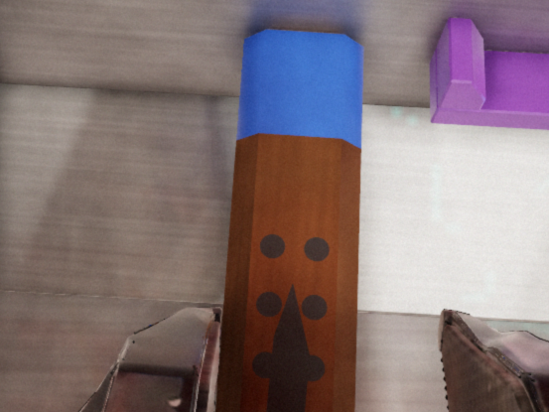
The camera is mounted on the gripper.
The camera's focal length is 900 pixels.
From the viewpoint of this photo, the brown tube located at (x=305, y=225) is 4.5 inches away.
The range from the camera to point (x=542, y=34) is 4.9 inches.
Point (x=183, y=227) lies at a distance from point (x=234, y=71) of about 1.0 inches.
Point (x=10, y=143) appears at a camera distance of 5.7 inches.
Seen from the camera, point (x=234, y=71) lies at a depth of 5.5 inches.
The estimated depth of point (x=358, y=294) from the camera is 5.8 inches.
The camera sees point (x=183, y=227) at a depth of 5.7 inches.
